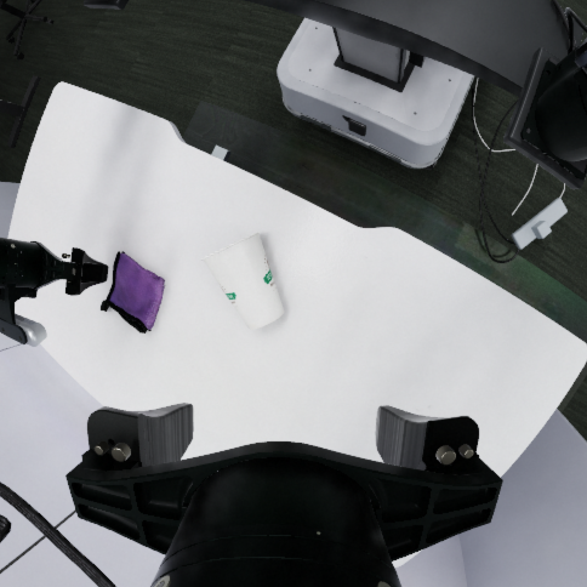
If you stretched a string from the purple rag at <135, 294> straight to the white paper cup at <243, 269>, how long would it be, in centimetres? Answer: 24.0 cm
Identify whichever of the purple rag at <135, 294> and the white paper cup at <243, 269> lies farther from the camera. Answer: The purple rag
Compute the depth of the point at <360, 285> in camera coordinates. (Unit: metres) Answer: 0.468 m
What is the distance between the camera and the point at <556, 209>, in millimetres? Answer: 953 mm
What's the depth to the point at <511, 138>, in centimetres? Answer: 24.5 cm
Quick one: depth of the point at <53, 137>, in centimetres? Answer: 56.4 cm
